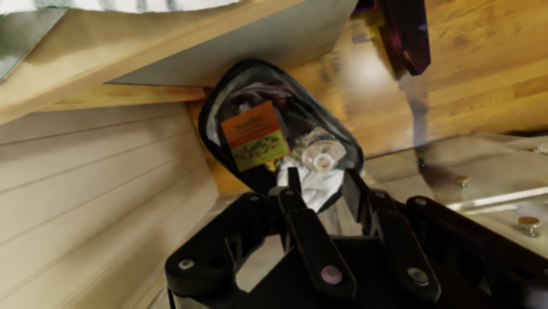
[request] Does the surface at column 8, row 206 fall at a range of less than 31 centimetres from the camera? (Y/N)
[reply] N.
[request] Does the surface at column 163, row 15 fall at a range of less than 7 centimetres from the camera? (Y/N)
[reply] N.
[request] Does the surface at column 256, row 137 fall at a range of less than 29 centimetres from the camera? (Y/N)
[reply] N.
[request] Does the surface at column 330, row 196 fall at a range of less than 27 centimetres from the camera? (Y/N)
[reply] N.
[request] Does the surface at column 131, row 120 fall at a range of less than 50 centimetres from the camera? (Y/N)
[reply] N.
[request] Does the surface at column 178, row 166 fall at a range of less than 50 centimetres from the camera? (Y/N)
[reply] N.
